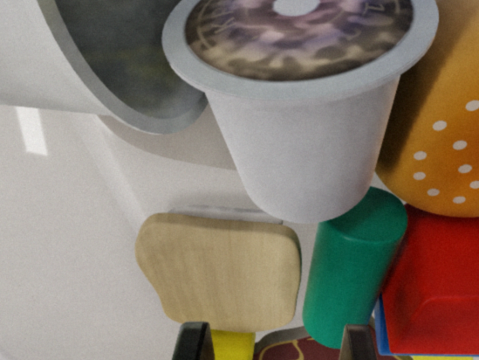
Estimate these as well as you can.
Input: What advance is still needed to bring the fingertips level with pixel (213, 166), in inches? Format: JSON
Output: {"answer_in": 1.6}
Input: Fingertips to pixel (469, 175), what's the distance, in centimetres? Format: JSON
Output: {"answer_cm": 7.2}
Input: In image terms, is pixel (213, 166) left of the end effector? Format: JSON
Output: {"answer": true}
